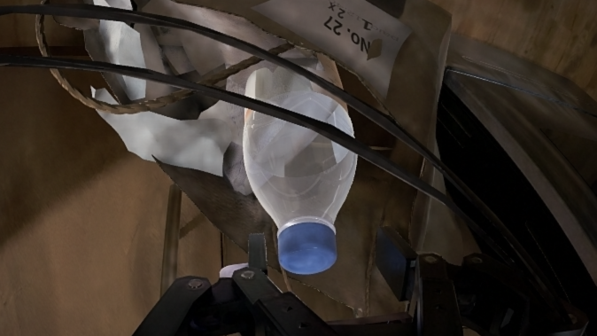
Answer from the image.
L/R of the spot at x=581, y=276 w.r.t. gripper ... right
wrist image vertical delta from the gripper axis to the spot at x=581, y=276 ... down: 0.075 metres
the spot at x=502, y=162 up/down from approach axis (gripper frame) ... up: 0.004 metres
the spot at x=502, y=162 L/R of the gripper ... right
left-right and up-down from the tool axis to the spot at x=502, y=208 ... right: 0.257 metres, down: 0.048 metres
